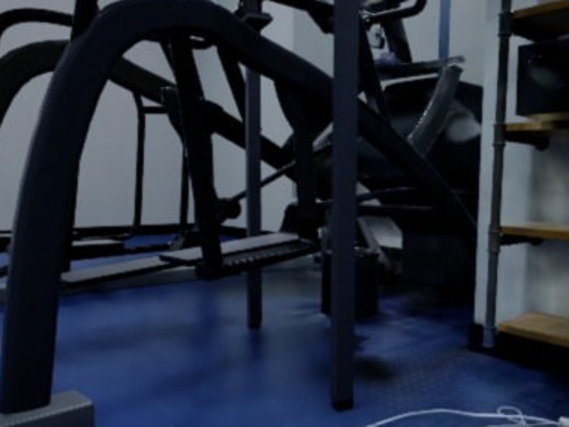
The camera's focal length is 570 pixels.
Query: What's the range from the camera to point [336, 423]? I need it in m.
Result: Maybe 1.21 m.
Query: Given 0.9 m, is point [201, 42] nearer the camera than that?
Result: No
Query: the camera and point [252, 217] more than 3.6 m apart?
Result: No
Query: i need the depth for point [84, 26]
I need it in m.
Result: About 1.26 m.
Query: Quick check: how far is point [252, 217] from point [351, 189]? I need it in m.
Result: It comes to 0.81 m.
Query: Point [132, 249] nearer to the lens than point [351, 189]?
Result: No
